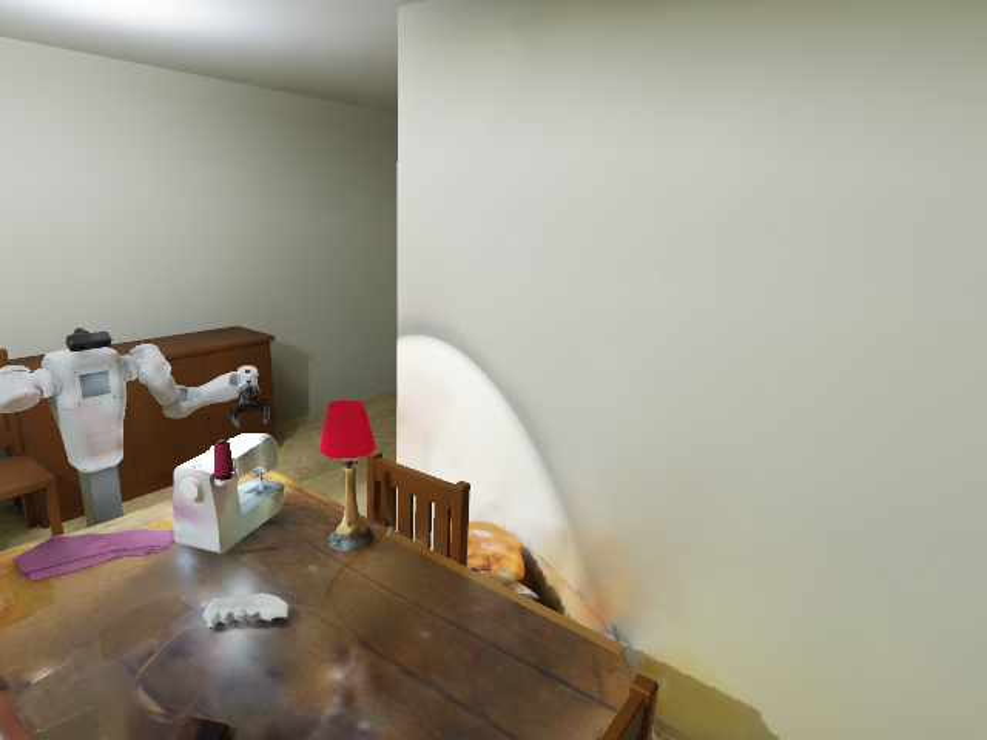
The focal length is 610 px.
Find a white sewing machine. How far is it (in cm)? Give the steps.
Location: (250, 504)
Opposite edges: (174, 493), (283, 493)
Size in pixels = 283 - 174 = 109 px
True size ≈ 36.2 cm
Distance = focal length · true size / size in pixels = 610 · 36.2 / 109 = 202.6 cm
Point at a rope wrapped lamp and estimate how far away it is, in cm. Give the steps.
Location: (353, 532)
Opposite edges: (347, 400), (347, 551)
Size in pixels = 551 - 400 = 151 px
True size ≈ 47.6 cm
Distance = focal length · true size / size in pixels = 610 · 47.6 / 151 = 192.3 cm
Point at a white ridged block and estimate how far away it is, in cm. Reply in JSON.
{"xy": [233, 606], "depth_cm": 156.0}
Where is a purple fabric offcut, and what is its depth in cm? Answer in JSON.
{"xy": [62, 548], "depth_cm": 184.5}
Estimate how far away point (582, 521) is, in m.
2.264
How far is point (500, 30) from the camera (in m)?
2.105
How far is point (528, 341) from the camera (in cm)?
227.4
